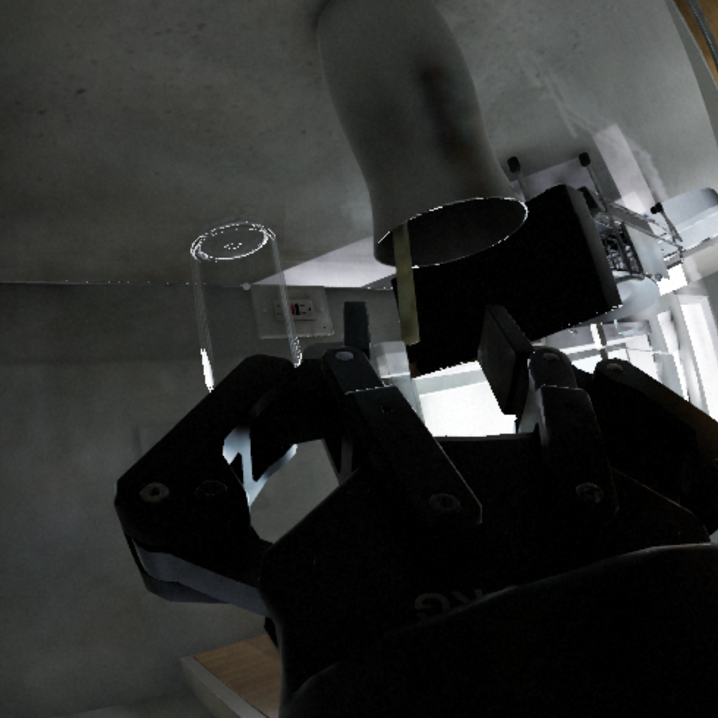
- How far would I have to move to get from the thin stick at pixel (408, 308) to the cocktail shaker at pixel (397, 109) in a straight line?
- It comes to 101 mm.
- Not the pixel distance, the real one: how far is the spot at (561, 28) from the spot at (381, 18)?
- ~177 mm
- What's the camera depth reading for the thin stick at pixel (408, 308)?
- Looks like 191 mm.
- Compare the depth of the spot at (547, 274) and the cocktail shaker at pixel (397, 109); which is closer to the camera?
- Pretty sure it's the cocktail shaker at pixel (397, 109).
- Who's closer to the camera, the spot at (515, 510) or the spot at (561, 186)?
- Looks like the spot at (515, 510).
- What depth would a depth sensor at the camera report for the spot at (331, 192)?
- The depth is 483 mm.
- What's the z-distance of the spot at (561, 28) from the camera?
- About 285 mm from the camera.
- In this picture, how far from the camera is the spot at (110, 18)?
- Close to 201 mm.
